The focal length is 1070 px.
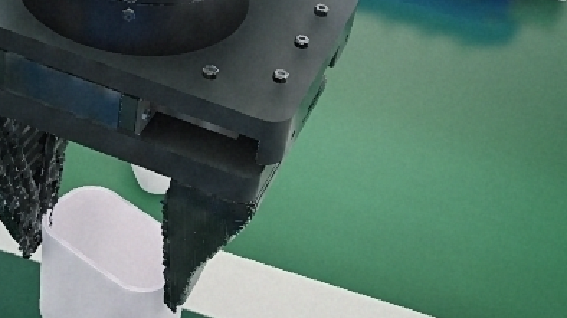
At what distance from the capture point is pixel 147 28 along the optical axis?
0.779 feet

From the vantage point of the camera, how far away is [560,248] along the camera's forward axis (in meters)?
0.529

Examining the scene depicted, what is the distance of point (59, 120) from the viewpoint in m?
0.250

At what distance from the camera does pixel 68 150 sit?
0.524m

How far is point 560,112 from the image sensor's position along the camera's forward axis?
621 millimetres

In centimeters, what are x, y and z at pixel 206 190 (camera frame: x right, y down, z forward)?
(-1.8, 0.7, 24.8)

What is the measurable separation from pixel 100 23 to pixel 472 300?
0.984 ft

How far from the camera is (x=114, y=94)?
24.1 cm

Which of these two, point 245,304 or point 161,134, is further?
point 245,304

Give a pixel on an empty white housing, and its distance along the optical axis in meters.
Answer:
(85,246), 0.355 meters

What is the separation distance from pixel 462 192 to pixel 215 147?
321 millimetres

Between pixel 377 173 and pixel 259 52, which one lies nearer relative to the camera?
pixel 259 52

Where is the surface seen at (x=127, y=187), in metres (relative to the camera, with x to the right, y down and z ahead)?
(-0.075, 0.014, 0.510)

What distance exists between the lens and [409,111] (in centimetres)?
59.7

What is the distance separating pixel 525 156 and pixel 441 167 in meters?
0.053

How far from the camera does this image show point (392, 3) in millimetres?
685

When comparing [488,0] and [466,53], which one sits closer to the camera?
[466,53]

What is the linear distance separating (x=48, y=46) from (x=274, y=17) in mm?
57
